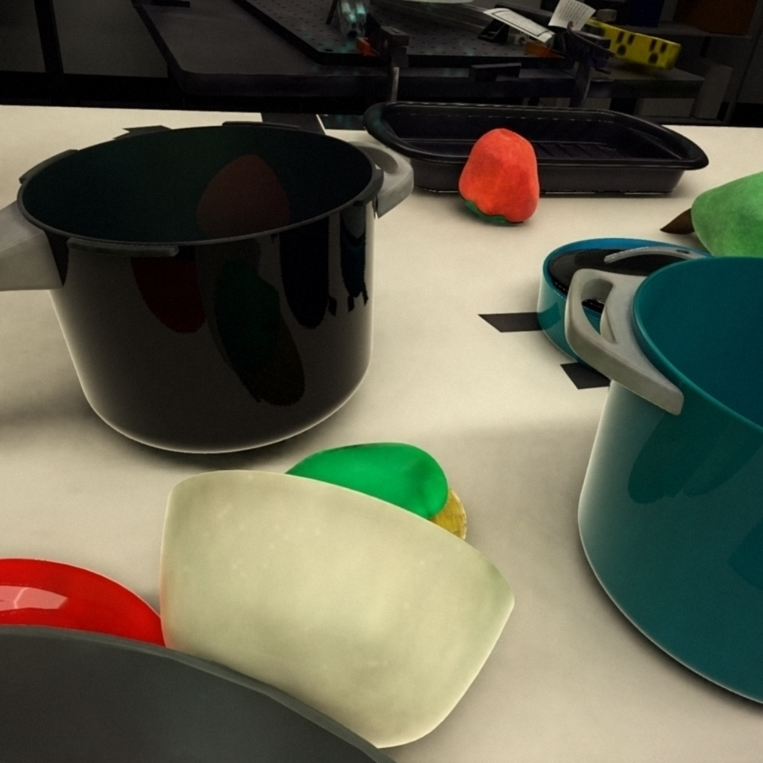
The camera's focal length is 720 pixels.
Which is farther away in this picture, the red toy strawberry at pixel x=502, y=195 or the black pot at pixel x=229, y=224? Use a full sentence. Of the red toy strawberry at pixel x=502, y=195 and the black pot at pixel x=229, y=224, the one sitting further away is the red toy strawberry.
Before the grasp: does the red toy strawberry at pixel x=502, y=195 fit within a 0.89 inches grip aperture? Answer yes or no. no
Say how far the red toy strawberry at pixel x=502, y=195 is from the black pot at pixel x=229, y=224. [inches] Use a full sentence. From the red toy strawberry at pixel x=502, y=195 to the black pot at pixel x=229, y=224 it is 7.8 inches.
